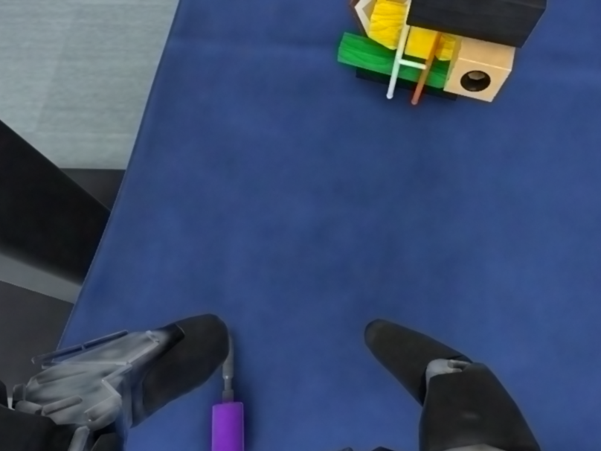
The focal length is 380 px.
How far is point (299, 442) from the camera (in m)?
0.179
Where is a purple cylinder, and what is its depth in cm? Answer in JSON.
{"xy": [223, 434], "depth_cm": 16.7}
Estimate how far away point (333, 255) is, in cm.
21.1
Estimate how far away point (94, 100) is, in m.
1.130
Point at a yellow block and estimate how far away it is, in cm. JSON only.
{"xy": [390, 21], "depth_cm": 19.2}
